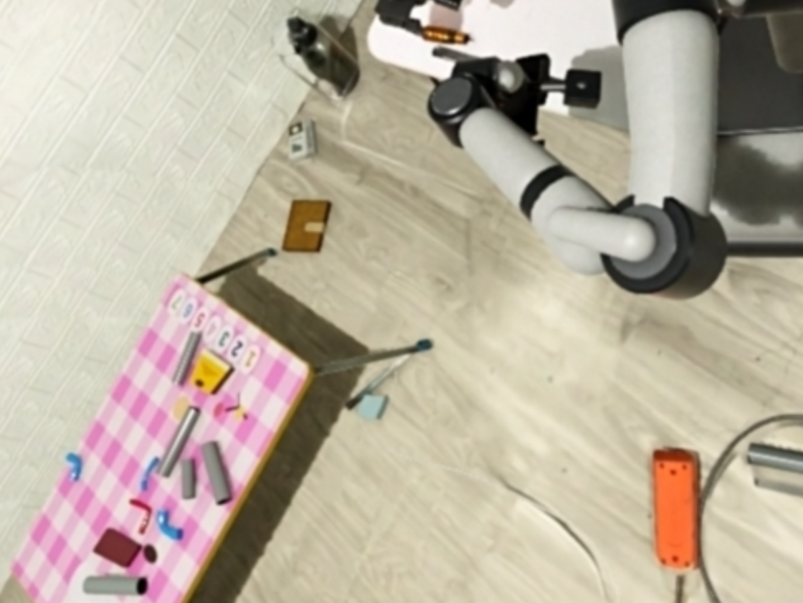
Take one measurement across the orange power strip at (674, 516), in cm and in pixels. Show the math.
Physical size ~ 16.6 cm
Opposite edges: (674, 451), (674, 568)
Size in pixels = 568 - 451 = 117 px
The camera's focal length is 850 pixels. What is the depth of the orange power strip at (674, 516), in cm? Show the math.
Depth = focal length * physical size / size in pixels = 850 * 16.6 / 117 = 120.6 cm
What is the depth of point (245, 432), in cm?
143.4
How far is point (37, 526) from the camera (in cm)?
160.1
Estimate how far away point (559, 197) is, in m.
0.775
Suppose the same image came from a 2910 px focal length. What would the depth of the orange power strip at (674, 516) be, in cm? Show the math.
Depth = focal length * physical size / size in pixels = 2910 * 16.6 / 117 = 412.9 cm
